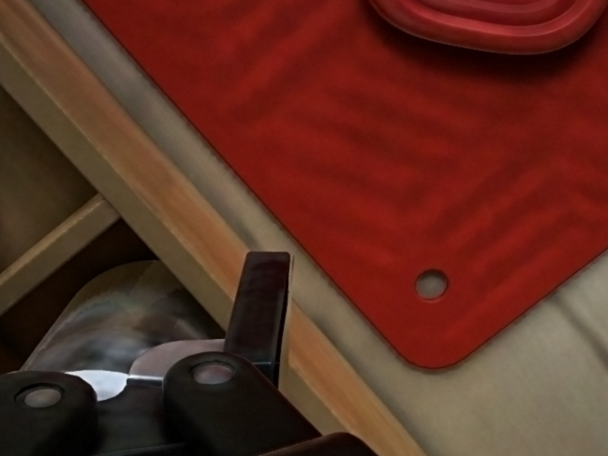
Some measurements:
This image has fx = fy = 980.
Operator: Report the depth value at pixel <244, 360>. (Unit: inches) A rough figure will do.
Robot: 5in
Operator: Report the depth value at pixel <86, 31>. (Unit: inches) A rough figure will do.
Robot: 10in
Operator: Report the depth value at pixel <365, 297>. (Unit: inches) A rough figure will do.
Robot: 11in
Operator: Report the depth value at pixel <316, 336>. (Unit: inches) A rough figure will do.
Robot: 11in
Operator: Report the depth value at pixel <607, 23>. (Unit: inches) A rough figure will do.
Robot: 10in
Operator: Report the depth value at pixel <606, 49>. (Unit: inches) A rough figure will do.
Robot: 10in
